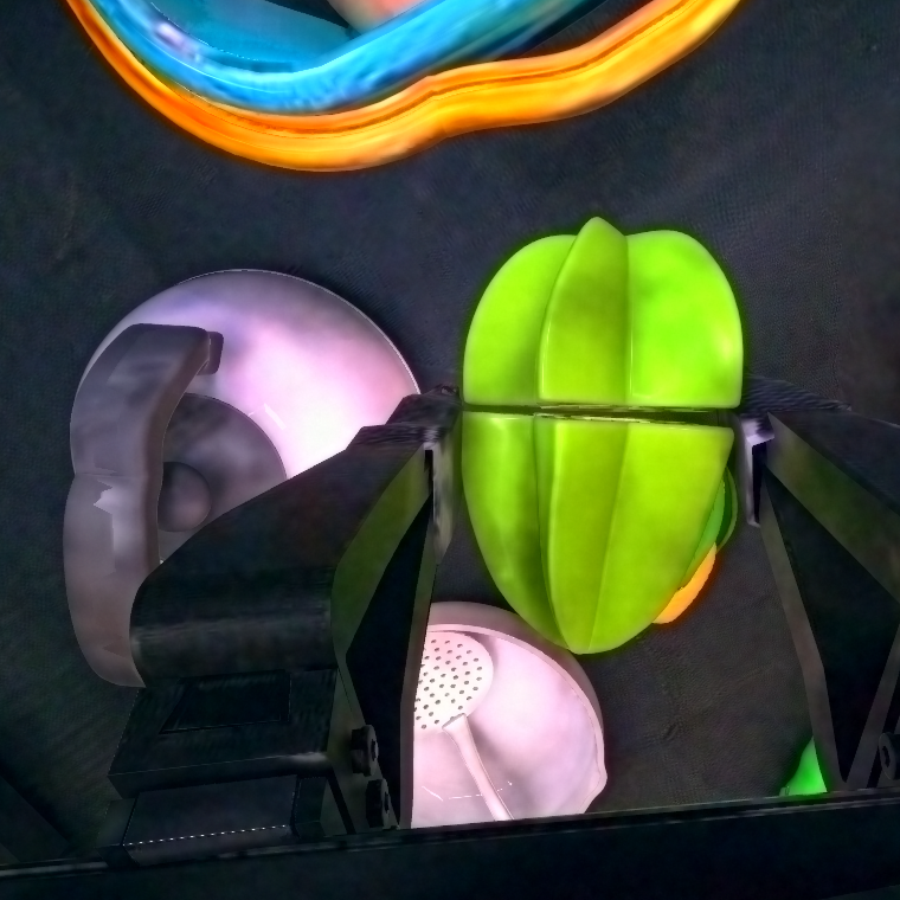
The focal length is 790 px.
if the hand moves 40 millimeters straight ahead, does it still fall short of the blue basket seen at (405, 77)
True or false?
true
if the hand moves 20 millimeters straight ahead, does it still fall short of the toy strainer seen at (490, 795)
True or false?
true
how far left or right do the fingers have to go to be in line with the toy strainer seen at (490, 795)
left 33 millimeters
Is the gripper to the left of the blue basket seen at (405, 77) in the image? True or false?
false
